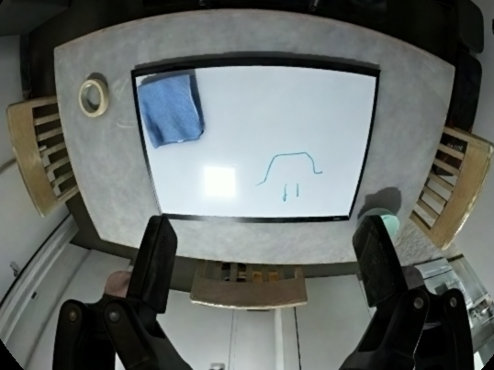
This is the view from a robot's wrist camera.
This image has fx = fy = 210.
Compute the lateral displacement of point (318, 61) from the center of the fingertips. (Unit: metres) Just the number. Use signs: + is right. +0.131
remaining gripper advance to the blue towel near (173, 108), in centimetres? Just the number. 35.2
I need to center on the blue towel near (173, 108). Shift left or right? left
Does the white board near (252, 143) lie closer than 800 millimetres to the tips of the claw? yep
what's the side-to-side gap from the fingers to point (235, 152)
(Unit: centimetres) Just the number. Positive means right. -4.7
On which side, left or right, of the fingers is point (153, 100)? left
